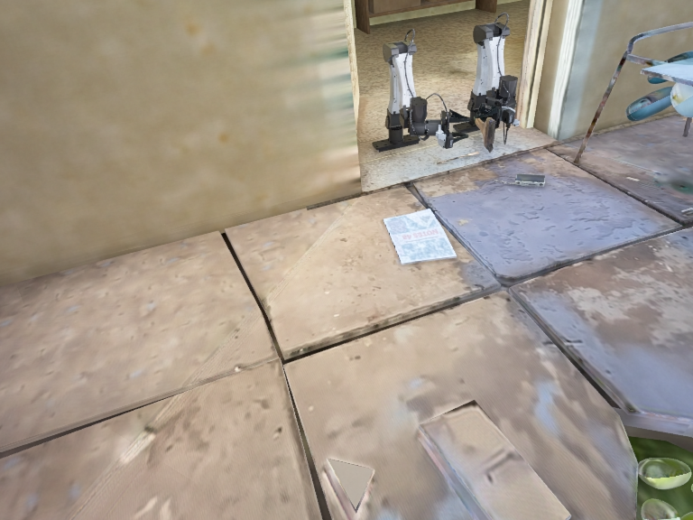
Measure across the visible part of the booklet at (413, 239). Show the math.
True size ≈ 16.6 cm
Edges: (393, 244), (444, 232)
Apparent size = √((444 − 393)² + (244 − 232)²) = 52 px
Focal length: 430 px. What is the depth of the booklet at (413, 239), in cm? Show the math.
Distance from the camera = focal length × true size ÷ apparent size = 430 × 16.6 ÷ 52 = 137.3 cm
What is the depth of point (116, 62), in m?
1.135
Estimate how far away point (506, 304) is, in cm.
107.9
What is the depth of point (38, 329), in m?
1.194
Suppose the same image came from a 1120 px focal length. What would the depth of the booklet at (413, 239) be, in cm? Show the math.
Distance from the camera = focal length × true size ÷ apparent size = 1120 × 16.6 ÷ 52 = 357.5 cm
